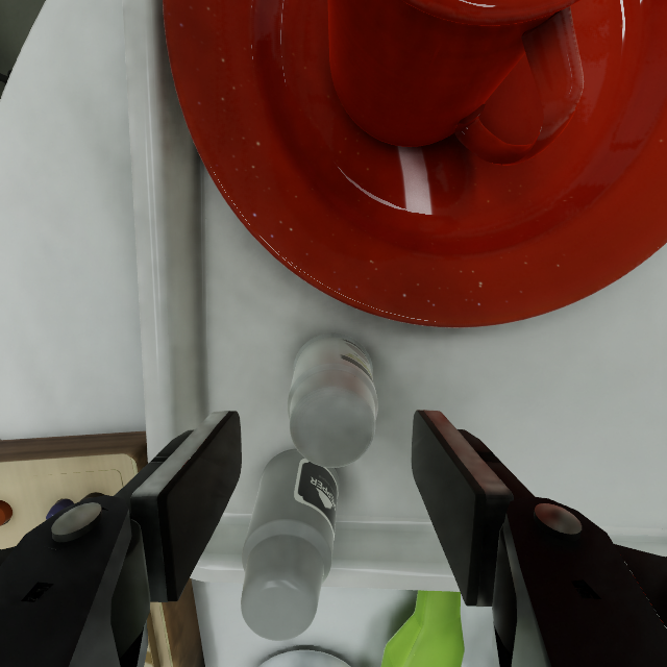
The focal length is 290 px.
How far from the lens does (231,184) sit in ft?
0.418

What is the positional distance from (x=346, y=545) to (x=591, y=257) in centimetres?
19.5

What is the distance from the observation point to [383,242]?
0.457ft

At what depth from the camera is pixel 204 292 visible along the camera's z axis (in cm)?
15.7

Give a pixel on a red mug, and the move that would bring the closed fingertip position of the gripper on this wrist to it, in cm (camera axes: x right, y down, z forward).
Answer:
[414, 62], offset (2.8, -11.7, 0.1)

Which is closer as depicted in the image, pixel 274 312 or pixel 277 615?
pixel 277 615

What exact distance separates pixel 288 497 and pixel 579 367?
0.173m

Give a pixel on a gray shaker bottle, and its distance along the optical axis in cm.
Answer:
(299,513), 12.6 cm

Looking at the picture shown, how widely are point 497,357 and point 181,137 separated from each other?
198mm

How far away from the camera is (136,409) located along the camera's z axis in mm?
173

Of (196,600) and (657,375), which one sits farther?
(196,600)

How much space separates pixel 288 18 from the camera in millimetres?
136

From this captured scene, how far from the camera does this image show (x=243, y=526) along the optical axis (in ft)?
0.566

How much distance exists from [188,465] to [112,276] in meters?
0.153

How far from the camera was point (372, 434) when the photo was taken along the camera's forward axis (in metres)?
0.095

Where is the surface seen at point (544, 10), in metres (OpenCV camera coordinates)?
(0.049, -0.075, 0.067)

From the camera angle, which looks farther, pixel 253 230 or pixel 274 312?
pixel 274 312

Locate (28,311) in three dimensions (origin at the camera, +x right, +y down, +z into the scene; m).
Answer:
(-0.174, -0.013, 0.165)

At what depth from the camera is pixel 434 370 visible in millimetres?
164
